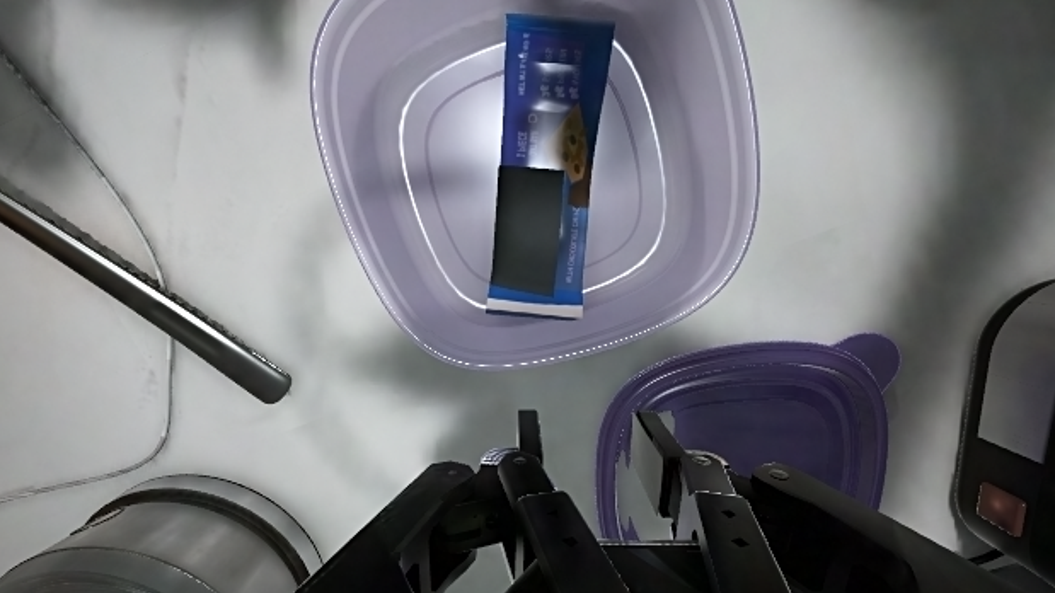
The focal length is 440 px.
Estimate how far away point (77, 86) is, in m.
0.22
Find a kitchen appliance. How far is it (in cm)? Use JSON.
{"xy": [1042, 387], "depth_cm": 21.4}
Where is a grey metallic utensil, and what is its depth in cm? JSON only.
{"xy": [43, 237], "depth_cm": 21.8}
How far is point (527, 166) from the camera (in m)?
0.21
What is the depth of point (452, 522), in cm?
11.5
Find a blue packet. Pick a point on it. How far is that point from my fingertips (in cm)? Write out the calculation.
Where the fingertips would meet: pixel (583, 433), depth ~ 17.0 cm
Blue packet: pixel (549, 128), depth ~ 20.4 cm
Forward = object depth - fingertip depth = 20.4 - 17.0 = 3.4 cm
Right of the fingertips ~ -1.0 cm
Down from the fingertips ~ -13.5 cm
Straight-line distance = sqrt(forward**2 + right**2 + down**2) = sqrt(3.4**2 + (-1.0)**2 + (-13.5)**2) = 14.0 cm
